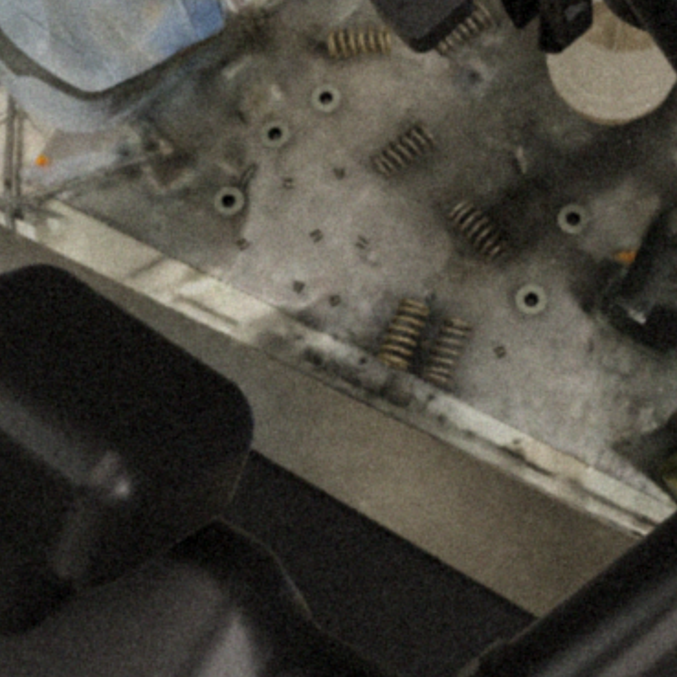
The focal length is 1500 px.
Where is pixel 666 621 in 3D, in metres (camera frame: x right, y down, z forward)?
(0.150, 0.129, 0.688)

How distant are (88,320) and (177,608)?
0.455 feet

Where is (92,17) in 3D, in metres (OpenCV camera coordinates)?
(-0.196, -0.256, 1.192)

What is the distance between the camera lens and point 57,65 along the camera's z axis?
116.6 cm

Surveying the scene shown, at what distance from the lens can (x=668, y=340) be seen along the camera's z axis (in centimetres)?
116.7

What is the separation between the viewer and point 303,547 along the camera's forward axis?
1905mm

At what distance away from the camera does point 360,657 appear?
0.745 metres

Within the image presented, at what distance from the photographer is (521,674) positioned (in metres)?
0.706

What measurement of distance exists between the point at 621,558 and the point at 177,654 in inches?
8.38

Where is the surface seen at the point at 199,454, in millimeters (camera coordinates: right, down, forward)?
(-59, 48, 648)

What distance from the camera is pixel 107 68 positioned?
118.6 centimetres

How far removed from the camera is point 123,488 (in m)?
0.614

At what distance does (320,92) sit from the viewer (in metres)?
1.257

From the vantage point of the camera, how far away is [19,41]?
3.742ft
